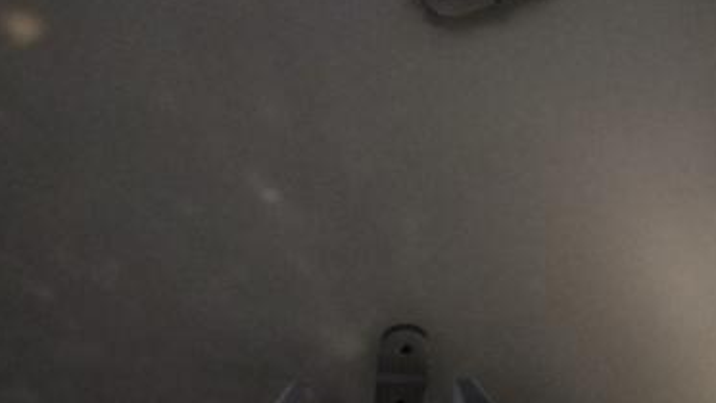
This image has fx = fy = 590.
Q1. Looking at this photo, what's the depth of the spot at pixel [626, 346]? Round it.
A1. 12 centimetres

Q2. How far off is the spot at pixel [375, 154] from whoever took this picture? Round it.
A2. 10 centimetres

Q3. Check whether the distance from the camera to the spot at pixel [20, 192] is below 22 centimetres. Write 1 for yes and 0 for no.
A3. 1

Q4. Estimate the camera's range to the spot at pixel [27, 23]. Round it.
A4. 9 centimetres

